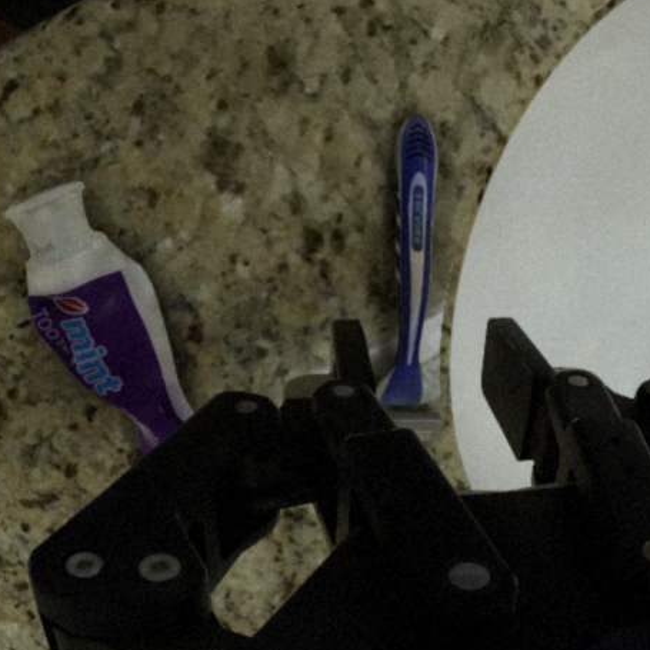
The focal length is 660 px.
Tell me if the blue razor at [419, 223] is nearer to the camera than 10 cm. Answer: No.
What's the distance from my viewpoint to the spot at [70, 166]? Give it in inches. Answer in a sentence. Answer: The distance from the camera to the spot at [70, 166] is 9.5 in.
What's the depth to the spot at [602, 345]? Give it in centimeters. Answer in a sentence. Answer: Seen from the camera, the spot at [602, 345] lies at a depth of 42.7 cm.
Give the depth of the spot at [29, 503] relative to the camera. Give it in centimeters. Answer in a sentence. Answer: In this image, the depth of the spot at [29, 503] is roughly 25.9 cm.
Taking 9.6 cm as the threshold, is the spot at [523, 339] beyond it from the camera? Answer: Yes.
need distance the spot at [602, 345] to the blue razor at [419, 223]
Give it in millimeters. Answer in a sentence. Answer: From the spot at [602, 345] to the blue razor at [419, 223] it is 248 mm.
